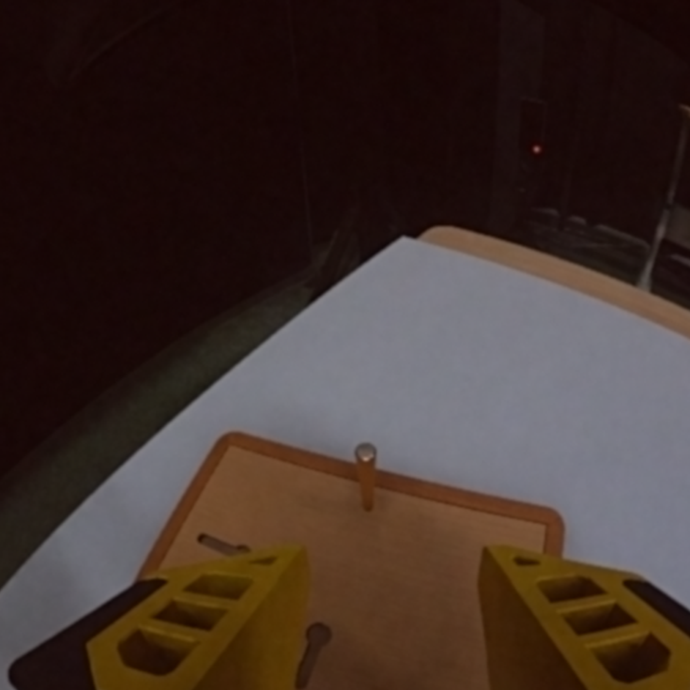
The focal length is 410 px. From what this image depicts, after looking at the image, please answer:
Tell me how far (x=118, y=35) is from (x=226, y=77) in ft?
3.516

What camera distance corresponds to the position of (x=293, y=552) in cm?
8.0

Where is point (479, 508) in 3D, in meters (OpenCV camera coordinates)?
(0.057, 0.069, 0.156)

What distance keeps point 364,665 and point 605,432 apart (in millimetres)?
183

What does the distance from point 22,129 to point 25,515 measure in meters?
0.952

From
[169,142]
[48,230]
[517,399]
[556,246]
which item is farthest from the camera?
[556,246]

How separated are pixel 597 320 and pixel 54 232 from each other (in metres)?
0.949

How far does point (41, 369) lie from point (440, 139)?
1243 mm

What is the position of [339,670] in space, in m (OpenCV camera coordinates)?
(-0.004, 0.116, 0.112)

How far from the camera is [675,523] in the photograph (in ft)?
0.488

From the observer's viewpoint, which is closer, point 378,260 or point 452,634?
point 452,634

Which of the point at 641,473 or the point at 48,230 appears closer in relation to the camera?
the point at 641,473

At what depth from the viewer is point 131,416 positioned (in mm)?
1054

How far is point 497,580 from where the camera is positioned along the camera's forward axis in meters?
0.068

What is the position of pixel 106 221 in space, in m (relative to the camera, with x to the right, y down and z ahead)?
(-0.538, -0.291, 0.786)

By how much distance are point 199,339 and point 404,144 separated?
3.015 ft

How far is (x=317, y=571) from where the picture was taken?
14.4 cm

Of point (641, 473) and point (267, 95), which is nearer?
point (641, 473)

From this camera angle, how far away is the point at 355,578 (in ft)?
0.459

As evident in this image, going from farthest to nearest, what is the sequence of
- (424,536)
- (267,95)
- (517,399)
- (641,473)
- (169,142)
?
(267,95) > (169,142) > (517,399) > (641,473) > (424,536)

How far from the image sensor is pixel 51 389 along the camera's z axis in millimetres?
823

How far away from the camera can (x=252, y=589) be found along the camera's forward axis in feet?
0.201

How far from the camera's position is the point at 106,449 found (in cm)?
96.8
